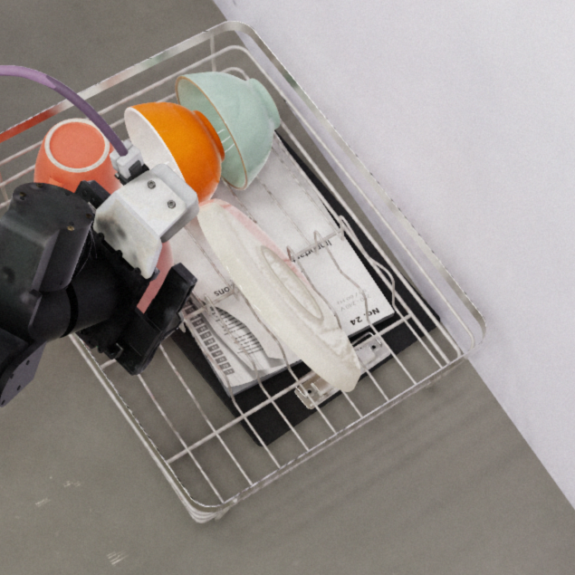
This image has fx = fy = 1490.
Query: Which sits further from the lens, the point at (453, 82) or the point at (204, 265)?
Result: the point at (204, 265)
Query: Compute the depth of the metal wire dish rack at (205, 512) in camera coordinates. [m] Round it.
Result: 1.2 m
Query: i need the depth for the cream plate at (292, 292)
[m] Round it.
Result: 1.3 m
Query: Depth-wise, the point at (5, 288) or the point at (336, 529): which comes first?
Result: the point at (5, 288)
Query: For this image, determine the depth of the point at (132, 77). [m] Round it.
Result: 1.5 m
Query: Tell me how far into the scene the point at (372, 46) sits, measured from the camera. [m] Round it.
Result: 1.3 m
